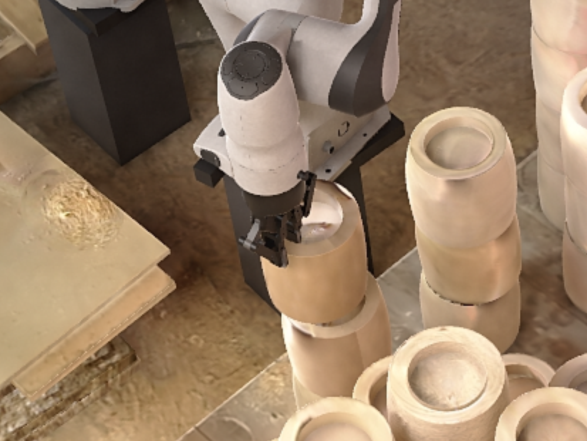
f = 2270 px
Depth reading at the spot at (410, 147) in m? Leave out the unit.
2.86
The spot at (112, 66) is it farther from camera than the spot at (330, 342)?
Yes.
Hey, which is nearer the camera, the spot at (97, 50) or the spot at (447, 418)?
spot at (447, 418)
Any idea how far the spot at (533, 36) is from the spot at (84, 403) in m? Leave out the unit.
0.85
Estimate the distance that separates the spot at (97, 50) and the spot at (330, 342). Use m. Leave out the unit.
0.74
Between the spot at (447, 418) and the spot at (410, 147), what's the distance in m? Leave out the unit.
0.51
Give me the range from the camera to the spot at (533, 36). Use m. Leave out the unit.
2.98
